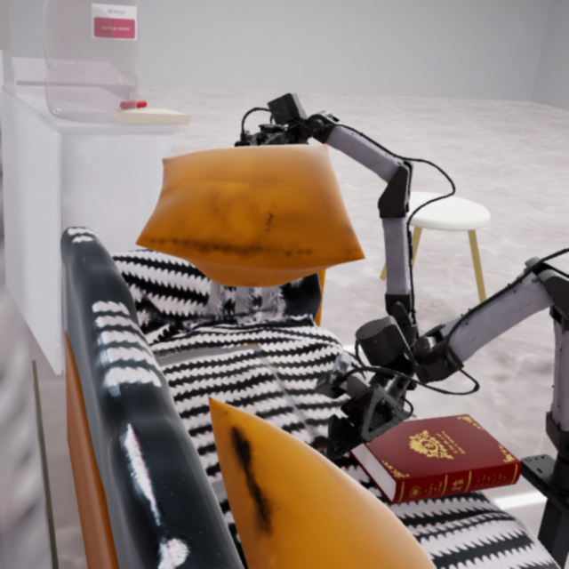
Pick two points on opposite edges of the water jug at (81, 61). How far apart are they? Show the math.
Actual size ~ 25.9 cm
Endpoints: (45, 61), (138, 61)
Size in the image = 138 - 45 = 93 px
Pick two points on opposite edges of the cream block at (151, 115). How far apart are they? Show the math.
Actual size ~ 22.5 cm
Endpoints: (117, 115), (190, 117)
Size in the image = sqrt((190 - 117)**2 + (117 - 115)**2) = 73 px
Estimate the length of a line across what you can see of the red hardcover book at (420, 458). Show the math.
Actual size ~ 28.5 cm
Endpoints: (361, 469), (503, 445)
Size in the image = sqrt((503 - 361)**2 + (469 - 445)**2) = 144 px
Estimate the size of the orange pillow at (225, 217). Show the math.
Actual size ~ 36.2 cm
Endpoints: (147, 220), (348, 213)
Size in the image = sqrt((348 - 147)**2 + (220 - 213)**2) = 201 px
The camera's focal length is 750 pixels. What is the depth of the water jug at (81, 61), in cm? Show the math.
Depth = focal length * actual size / size in the image = 750 * 25.9 / 93 = 208.9 cm
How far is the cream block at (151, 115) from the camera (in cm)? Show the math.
Depth = focal length * actual size / size in the image = 750 * 22.5 / 73 = 231.2 cm
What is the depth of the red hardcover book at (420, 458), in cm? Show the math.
Depth = focal length * actual size / size in the image = 750 * 28.5 / 144 = 148.4 cm
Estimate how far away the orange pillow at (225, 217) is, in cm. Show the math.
Depth = focal length * actual size / size in the image = 750 * 36.2 / 201 = 135.1 cm
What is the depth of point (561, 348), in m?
1.276
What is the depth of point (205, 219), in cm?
129.8
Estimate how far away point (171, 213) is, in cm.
131.4
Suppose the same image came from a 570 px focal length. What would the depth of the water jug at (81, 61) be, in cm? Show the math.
Depth = focal length * actual size / size in the image = 570 * 25.9 / 93 = 158.7 cm
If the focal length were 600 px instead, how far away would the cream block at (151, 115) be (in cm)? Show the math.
Depth = focal length * actual size / size in the image = 600 * 22.5 / 73 = 184.9 cm
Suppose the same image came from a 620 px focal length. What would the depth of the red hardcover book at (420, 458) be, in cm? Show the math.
Depth = focal length * actual size / size in the image = 620 * 28.5 / 144 = 122.7 cm
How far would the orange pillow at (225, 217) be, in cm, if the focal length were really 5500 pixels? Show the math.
Depth = focal length * actual size / size in the image = 5500 * 36.2 / 201 = 990.5 cm
